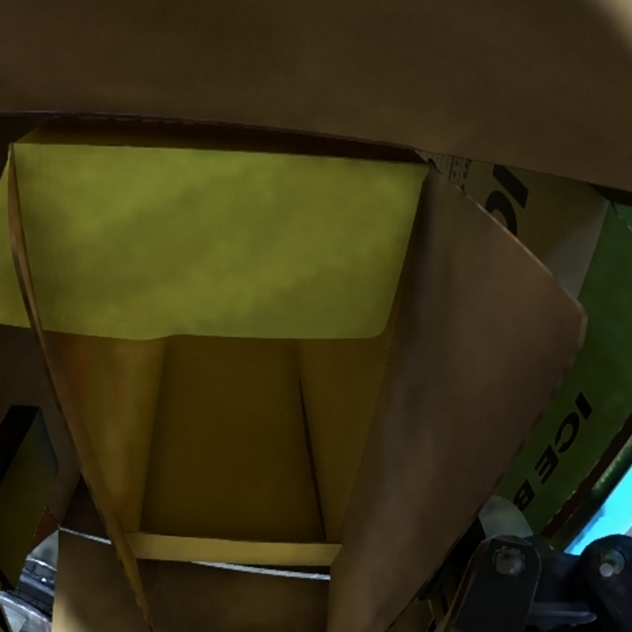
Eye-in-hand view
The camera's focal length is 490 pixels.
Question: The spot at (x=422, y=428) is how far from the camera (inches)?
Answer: 2.8 inches.

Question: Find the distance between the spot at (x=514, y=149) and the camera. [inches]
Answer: 2.7 inches.

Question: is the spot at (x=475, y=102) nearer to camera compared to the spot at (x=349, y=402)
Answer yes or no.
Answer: Yes.

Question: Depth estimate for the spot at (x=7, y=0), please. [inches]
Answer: 2.0 inches.

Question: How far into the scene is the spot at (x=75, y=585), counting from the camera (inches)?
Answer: 5.7 inches.

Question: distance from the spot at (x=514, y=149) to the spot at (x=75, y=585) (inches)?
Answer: 7.3 inches.

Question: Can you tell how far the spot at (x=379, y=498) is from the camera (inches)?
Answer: 3.6 inches.

